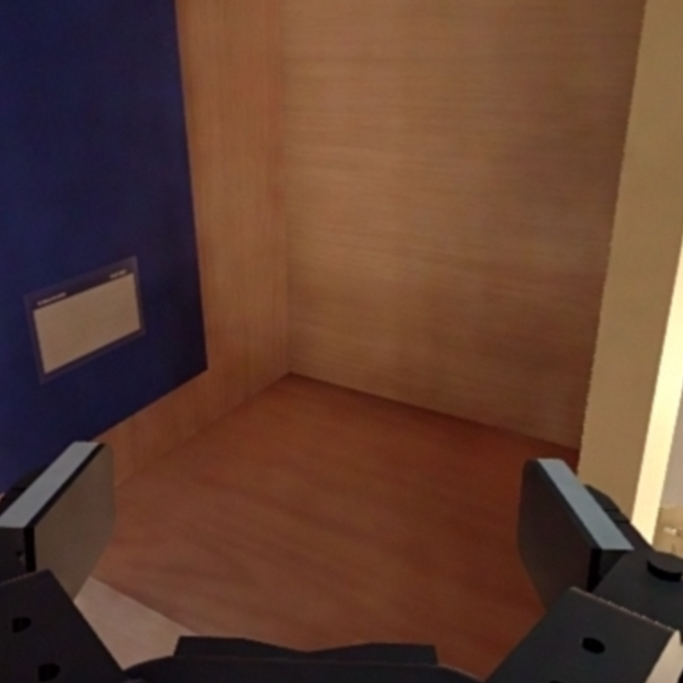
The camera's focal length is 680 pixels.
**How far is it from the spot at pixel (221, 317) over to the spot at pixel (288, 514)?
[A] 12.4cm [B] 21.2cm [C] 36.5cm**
B

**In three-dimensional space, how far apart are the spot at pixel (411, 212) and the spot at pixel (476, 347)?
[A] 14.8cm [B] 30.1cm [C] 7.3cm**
A

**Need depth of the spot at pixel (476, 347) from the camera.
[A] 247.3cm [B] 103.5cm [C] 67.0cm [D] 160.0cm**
C

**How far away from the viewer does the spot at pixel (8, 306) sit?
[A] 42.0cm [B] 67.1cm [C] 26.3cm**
A

